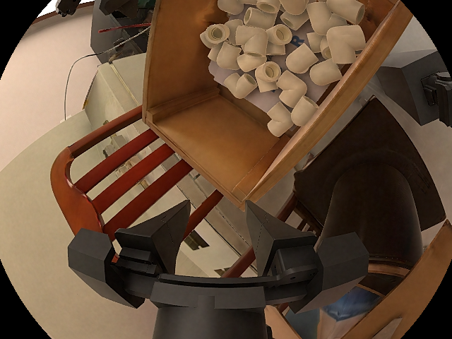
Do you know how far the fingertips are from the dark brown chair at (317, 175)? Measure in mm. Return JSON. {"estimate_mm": 415}
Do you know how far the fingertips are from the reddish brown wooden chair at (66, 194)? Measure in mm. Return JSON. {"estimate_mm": 319}
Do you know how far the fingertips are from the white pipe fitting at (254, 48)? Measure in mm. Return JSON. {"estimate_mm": 214}
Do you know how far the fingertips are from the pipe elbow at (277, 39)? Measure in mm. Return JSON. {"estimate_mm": 236}
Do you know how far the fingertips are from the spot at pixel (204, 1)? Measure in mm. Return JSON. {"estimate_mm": 344}
